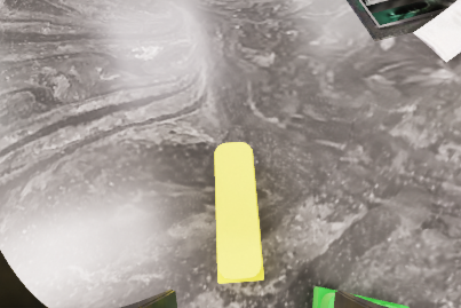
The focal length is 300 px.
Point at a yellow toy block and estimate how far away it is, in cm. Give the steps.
Pixel: (231, 181)
Edge pixels: (236, 142), (240, 281)
Apparent size = √((240 - 236)² + (281 - 142)²) = 139 px
True size ≈ 9.2 cm
Distance = focal length · true size / apparent size = 300 · 9.2 / 139 = 19.9 cm
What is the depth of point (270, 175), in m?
0.276
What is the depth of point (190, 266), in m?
0.241
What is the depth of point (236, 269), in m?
0.189
